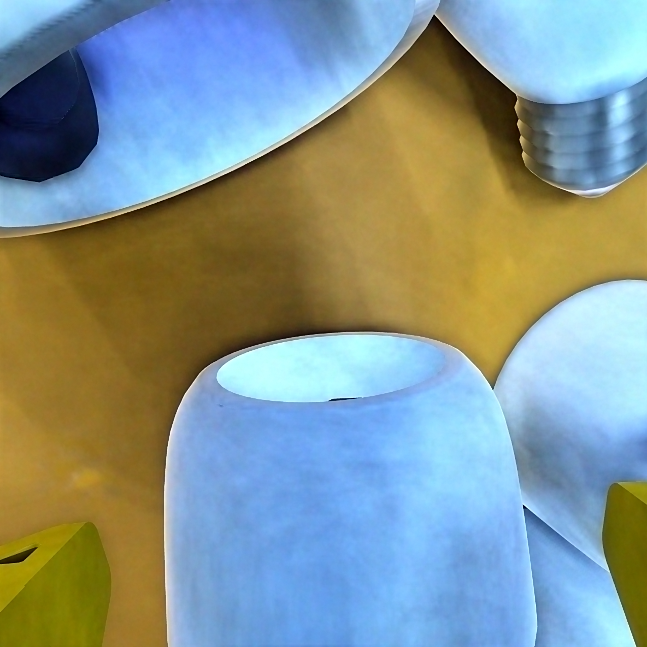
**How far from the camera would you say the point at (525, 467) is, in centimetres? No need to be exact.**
roughly 14 cm

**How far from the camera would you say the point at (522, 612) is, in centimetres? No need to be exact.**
roughly 9 cm

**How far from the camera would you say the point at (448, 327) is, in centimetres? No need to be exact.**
roughly 14 cm

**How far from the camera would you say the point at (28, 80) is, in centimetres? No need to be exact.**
roughly 9 cm

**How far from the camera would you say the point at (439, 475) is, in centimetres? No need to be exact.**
roughly 8 cm

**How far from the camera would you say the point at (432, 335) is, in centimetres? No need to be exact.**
roughly 14 cm

